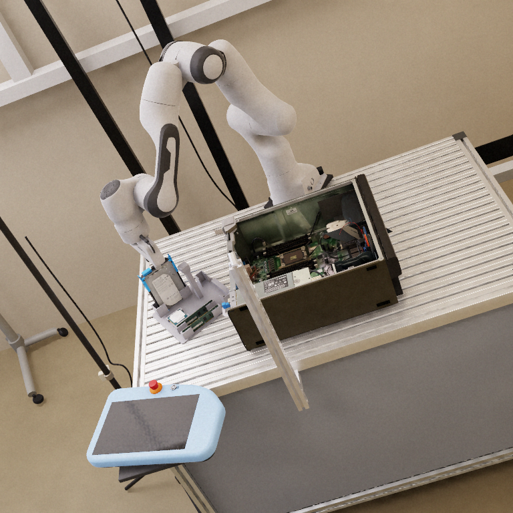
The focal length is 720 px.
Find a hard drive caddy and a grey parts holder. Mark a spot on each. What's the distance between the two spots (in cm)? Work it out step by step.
Hard drive caddy: at (163, 284), depth ≈ 224.4 cm
Grey parts holder: at (200, 296), depth ≈ 227.6 cm
Difference across the image ≈ 11.8 cm
Depth difference = 227.6 − 224.4 = 3.2 cm
Total distance = √(difference across the image² + depth difference²) = √(11.8² + 3.2²) = 12.2 cm
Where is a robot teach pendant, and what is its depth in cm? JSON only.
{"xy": [153, 434], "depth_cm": 185.8}
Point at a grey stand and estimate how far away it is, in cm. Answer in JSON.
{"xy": [12, 338], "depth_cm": 369.8}
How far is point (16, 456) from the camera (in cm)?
324.4
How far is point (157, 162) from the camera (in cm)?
200.0
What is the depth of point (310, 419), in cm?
211.7
